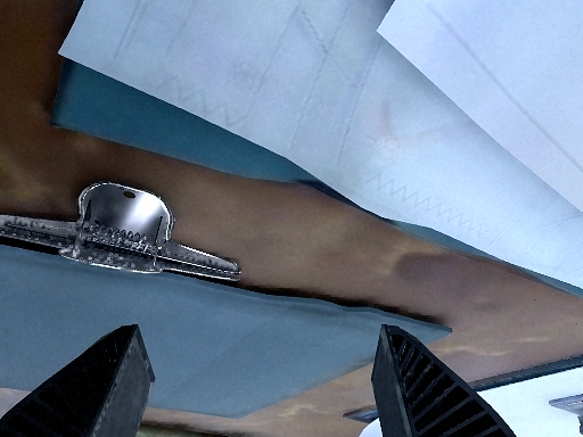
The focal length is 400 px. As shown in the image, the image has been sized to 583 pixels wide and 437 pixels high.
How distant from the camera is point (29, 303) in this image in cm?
29.5

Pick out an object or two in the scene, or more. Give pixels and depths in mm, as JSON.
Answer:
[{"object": "silver metal clip", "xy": [136, 223], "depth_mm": 222}]

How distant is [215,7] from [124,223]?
0.458 ft

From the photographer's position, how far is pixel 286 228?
0.226m

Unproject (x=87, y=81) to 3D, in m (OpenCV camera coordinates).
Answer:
(-0.076, -0.051, 0.148)

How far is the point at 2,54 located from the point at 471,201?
0.201m

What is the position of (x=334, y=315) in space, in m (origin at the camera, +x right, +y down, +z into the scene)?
(0.031, 0.071, 0.292)

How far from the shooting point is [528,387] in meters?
0.432

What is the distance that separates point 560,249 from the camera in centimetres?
21.8

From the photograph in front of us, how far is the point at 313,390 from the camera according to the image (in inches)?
18.96

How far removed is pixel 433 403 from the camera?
0.096 m

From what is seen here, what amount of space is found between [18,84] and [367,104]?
13.5cm

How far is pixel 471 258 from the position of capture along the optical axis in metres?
0.237

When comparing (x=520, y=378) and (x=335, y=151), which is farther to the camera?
(x=520, y=378)

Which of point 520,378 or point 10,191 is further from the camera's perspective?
point 520,378

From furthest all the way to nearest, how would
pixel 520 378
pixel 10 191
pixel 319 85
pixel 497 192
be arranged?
pixel 520 378, pixel 10 191, pixel 497 192, pixel 319 85

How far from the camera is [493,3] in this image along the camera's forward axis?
11.0 cm

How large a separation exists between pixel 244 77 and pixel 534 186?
141mm
